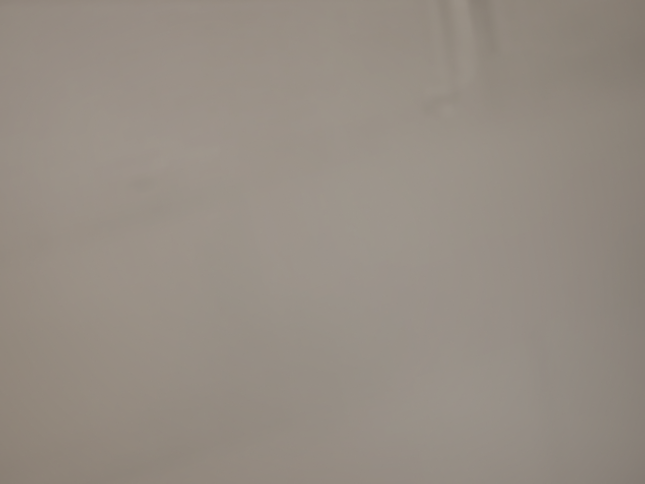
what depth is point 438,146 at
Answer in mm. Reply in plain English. In this image, the depth of point 438,146 is roughly 334 mm.
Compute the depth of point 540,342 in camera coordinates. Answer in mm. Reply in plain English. From the lens, point 540,342 is about 347 mm away.
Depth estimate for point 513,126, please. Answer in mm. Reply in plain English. The distance from the camera to point 513,126 is 340 mm.
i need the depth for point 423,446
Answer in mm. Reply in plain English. The camera sees point 423,446 at a depth of 340 mm.
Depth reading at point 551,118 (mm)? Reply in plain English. The camera sees point 551,118 at a depth of 343 mm.
